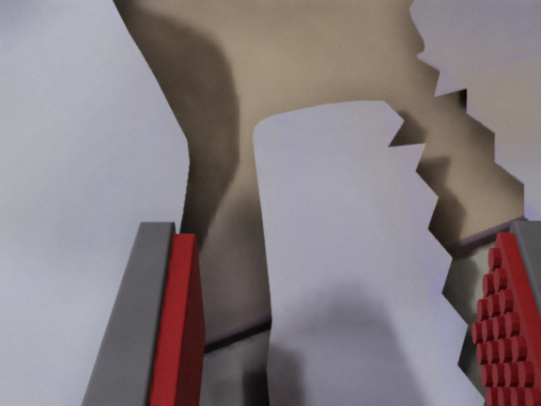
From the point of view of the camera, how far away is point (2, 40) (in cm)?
18.5

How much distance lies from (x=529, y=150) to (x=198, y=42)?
0.08 metres

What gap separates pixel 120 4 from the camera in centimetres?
20.4

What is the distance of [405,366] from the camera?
0.14 metres

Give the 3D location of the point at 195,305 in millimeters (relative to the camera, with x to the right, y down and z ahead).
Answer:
(-10, 14, 113)

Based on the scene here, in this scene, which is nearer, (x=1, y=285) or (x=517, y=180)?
(x=1, y=285)

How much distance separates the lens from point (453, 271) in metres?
0.15

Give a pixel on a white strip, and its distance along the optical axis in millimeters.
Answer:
(332, 309), 141 millimeters

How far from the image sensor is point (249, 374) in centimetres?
14.1

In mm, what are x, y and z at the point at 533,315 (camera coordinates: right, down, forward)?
(32, 14, 101)

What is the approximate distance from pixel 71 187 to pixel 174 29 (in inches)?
2.33

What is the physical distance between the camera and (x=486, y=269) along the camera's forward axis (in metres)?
0.15

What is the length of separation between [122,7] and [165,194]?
2.69 inches

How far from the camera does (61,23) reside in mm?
172

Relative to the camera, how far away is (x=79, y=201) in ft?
0.50

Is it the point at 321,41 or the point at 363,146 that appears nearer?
the point at 363,146

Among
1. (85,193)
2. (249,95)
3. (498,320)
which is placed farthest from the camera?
(249,95)

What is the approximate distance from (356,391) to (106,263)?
0.05 meters
